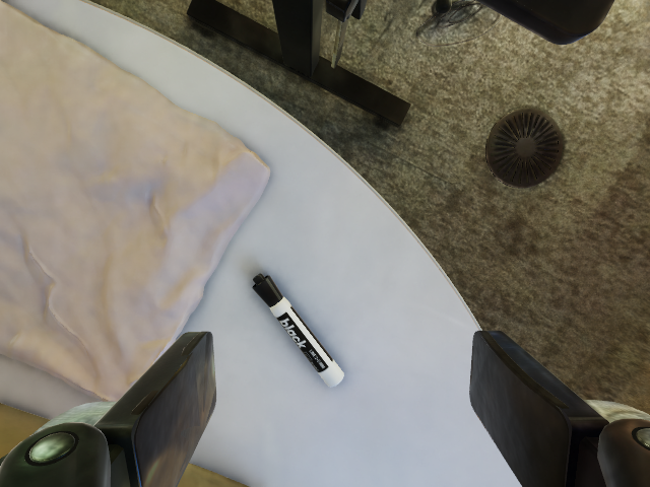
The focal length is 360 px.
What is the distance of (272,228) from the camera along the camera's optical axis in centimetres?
31.6

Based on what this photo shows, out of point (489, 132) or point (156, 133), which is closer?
point (156, 133)

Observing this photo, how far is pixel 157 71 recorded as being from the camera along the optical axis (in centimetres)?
29.5

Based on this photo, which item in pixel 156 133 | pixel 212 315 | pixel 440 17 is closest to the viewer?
pixel 156 133

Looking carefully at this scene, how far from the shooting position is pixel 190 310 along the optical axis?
0.317 m

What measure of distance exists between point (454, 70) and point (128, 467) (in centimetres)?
113.1

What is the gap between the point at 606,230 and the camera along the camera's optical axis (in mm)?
1063

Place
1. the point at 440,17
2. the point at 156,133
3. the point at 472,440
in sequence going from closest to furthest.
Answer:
the point at 156,133, the point at 472,440, the point at 440,17

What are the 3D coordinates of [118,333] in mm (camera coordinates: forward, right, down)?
(302, -175, 76)

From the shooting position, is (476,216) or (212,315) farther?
(476,216)

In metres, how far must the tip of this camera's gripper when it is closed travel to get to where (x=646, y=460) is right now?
0.066

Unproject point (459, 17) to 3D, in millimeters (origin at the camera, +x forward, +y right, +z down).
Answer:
(966, 365, -613)

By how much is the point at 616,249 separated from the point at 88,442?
53.96 inches

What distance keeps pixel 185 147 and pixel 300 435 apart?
0.286 metres

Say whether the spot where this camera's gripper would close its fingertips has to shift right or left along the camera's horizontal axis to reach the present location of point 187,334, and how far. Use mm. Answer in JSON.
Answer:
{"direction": "left", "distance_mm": 38}

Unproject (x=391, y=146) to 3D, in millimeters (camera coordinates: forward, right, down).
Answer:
(1009, 188, -275)

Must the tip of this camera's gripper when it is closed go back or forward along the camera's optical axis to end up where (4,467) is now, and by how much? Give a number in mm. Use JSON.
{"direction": "back", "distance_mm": 55}

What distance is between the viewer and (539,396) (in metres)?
0.063

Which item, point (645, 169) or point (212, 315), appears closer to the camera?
point (212, 315)

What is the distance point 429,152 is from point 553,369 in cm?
78.8

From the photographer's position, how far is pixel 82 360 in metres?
0.313

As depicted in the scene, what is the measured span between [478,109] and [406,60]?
0.800 ft

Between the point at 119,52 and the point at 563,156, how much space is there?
1.133 metres

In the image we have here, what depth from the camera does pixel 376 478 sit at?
355 mm

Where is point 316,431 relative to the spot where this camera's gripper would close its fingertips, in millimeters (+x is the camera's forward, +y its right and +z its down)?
(246, -13, 152)

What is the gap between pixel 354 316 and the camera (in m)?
0.330

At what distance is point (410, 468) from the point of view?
35.5cm
